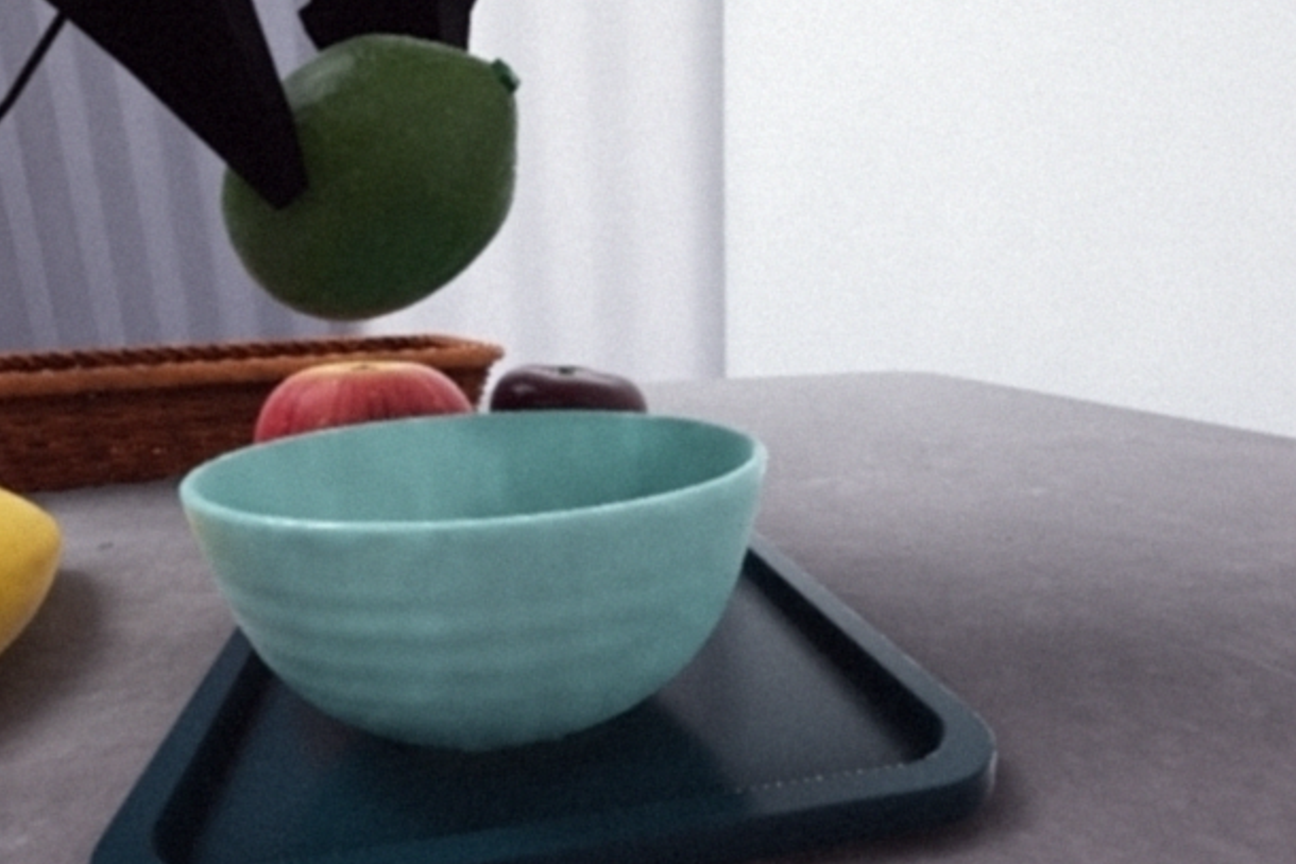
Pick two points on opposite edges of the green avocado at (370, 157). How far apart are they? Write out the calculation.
True span ~ 6.2 cm
Edge pixels: (363, 320), (376, 36)
Span in the image = sqrt((376 - 363)**2 + (320 - 36)**2) = 284 px
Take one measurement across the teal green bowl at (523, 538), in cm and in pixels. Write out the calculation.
True span ~ 9.4 cm
Edge pixels: (214, 581), (736, 581)
Span in the image = 736 - 214 = 522 px
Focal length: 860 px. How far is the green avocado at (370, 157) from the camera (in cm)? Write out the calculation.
Depth = focal length * true span / span in the image = 860 * 6.2 / 284 = 18.8 cm
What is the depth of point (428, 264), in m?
0.200
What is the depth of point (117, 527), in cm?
37.5
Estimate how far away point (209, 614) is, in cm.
27.1
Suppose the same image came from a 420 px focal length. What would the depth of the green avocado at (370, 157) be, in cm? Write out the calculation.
Depth = focal length * true span / span in the image = 420 * 6.2 / 284 = 9.2 cm
